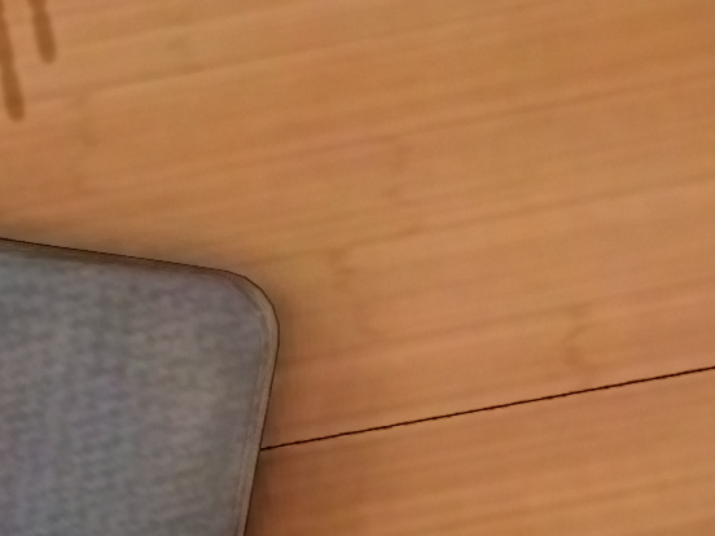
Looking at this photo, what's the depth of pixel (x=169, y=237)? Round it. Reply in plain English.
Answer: From the viewpoint of this photo, pixel (x=169, y=237) is 29 cm away.
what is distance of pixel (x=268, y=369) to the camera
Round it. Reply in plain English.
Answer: From where the picture was taken, pixel (x=268, y=369) is about 27 cm away.
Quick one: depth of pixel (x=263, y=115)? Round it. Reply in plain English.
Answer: Pixel (x=263, y=115) lies at roughly 29 cm from the camera.
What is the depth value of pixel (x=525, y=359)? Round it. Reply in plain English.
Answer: The distance from the camera to pixel (x=525, y=359) comes out to 29 cm.
